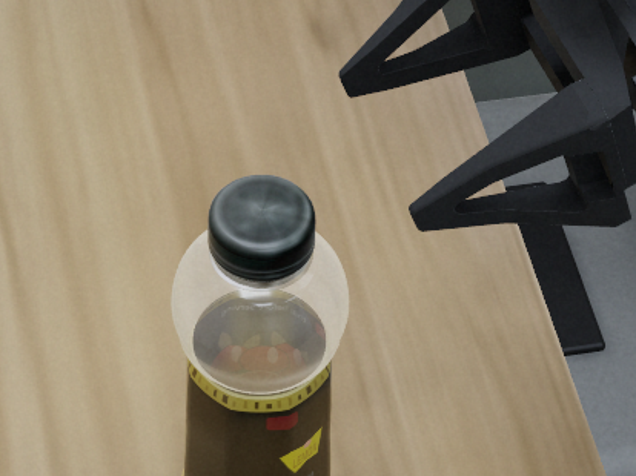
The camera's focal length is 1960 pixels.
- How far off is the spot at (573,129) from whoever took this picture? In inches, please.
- 26.7 in.
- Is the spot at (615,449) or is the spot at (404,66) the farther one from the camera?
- The spot at (615,449).
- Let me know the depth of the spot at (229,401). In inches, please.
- 31.5 in.
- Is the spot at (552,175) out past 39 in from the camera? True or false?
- True.
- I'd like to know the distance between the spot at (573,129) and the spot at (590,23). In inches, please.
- 1.8 in.
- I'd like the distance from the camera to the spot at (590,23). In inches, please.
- 27.6 in.
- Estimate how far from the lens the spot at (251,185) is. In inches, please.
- 29.8 in.
